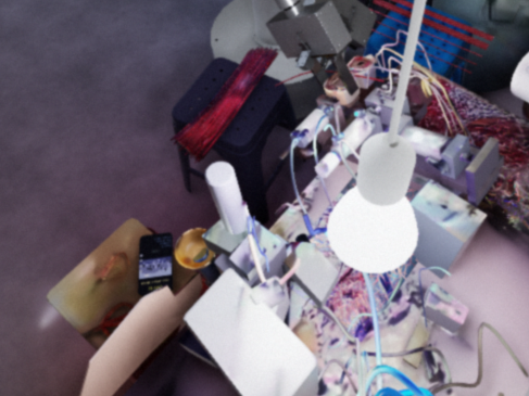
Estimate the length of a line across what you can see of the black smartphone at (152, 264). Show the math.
Real size ≈ 8.3 cm
Edges: (139, 264), (172, 264)
Size in pixels = 172 - 139 = 33 px
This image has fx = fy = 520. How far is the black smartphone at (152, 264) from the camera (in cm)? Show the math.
Distance = focal length * real size / size in pixels = 520 * 8.3 / 33 = 130.8 cm
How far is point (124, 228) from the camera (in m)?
1.36
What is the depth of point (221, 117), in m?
1.51
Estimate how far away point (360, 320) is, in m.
0.94
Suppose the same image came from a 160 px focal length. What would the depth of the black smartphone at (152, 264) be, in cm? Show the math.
Distance = focal length * real size / size in pixels = 160 * 8.3 / 33 = 40.2 cm
